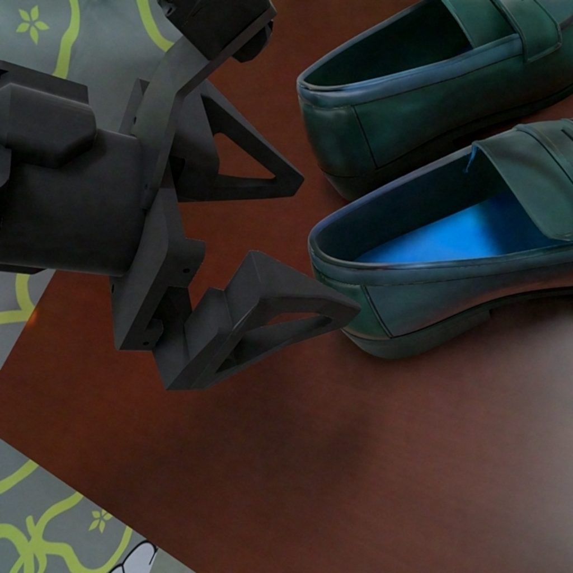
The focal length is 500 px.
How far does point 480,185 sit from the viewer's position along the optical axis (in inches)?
12.44

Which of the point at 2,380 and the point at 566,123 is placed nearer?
the point at 566,123

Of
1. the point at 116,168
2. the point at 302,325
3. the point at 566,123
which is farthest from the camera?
the point at 566,123

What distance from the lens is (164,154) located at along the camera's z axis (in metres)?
0.167

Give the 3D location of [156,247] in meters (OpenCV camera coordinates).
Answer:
(-0.044, -0.013, 0.169)

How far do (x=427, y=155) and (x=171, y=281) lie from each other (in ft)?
0.854

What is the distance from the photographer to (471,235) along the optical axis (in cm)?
31.5

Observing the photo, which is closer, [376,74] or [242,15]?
[242,15]

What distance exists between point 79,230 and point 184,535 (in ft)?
0.846

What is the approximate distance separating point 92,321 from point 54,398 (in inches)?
3.12

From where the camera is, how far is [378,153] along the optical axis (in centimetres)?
34.8

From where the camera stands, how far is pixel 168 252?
0.525 ft

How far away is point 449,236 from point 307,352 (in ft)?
0.419

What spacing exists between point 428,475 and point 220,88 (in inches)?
18.14

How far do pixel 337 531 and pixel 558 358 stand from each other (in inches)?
6.45

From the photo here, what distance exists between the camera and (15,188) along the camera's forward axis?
0.160 m

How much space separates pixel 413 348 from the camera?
12.27 inches

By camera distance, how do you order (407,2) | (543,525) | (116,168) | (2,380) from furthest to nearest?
(2,380)
(407,2)
(543,525)
(116,168)

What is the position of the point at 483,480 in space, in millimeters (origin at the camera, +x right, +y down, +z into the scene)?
(109, 108, 277)

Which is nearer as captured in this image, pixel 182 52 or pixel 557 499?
pixel 182 52

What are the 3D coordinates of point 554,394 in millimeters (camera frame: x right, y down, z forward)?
(149, 60, 279)

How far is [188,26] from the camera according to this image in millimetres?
143

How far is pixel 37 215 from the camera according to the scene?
6.51 inches
